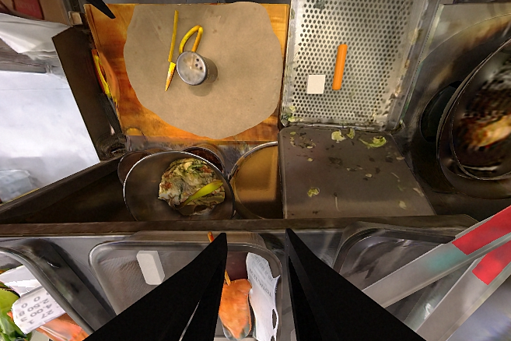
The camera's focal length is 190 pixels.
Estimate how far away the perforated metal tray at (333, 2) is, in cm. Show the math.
Actual size ≈ 31.2 cm
Edges: (288, 29), (426, 40)
Apparent size = sqrt((426 - 288)^2 + (40 - 29)^2) = 138 px
Depth = focal length * actual size / apparent size = 190 * 31.2 / 138 = 43.0 cm
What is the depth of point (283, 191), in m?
0.370
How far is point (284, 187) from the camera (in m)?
0.377
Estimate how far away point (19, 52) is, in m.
0.742
